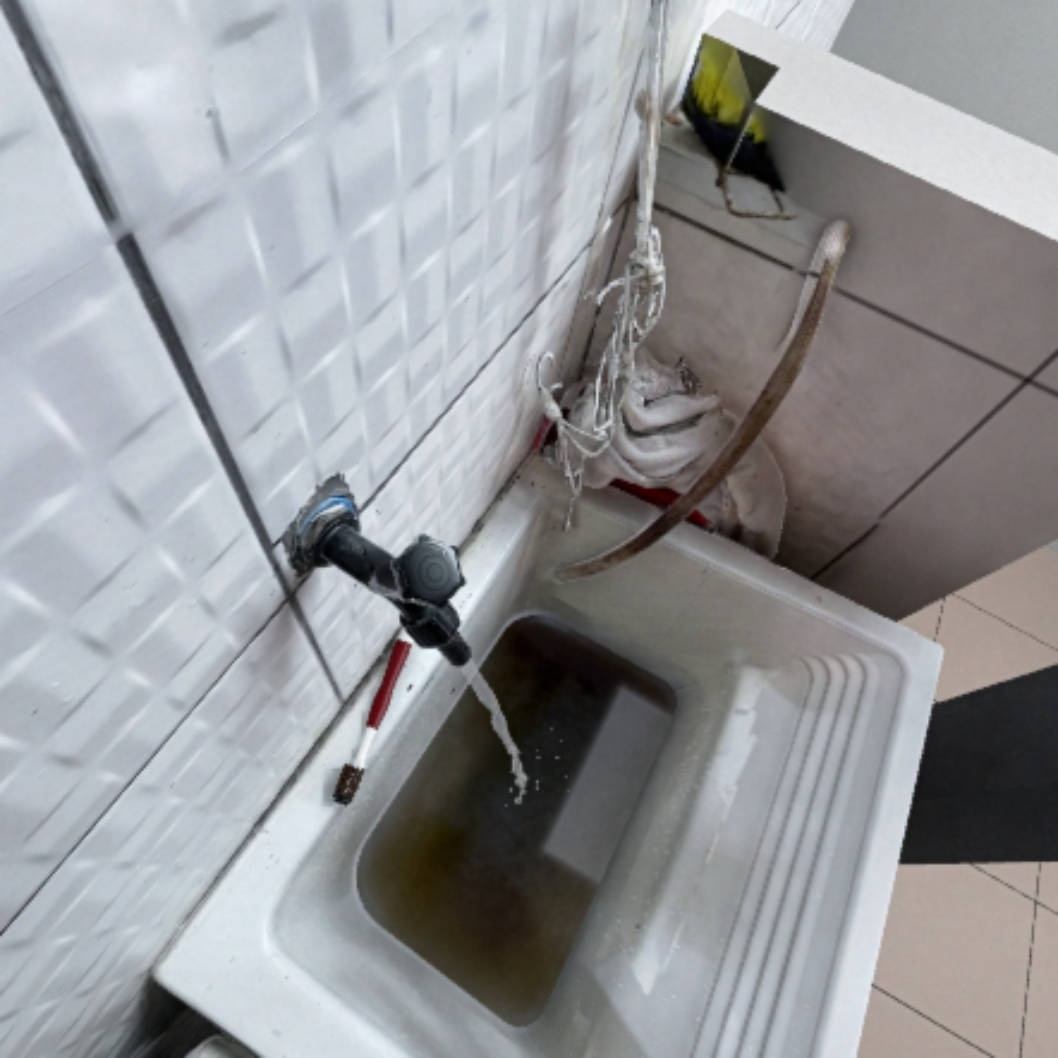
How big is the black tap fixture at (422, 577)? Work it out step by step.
True size: about 3.1 cm
Endpoints: (402, 600), (452, 545)
Size in pixels = sqrt((452 - 402)^2 + (600 - 545)^2) = 74 px
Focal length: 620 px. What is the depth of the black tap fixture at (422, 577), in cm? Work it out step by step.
Depth = focal length * true size / size in pixels = 620 * 3.1 / 74 = 26.0 cm
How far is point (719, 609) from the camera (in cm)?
66.5
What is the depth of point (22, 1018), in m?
0.293
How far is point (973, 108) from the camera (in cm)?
124.4
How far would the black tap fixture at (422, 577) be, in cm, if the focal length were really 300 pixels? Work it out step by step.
Depth = focal length * true size / size in pixels = 300 * 3.1 / 74 = 12.6 cm
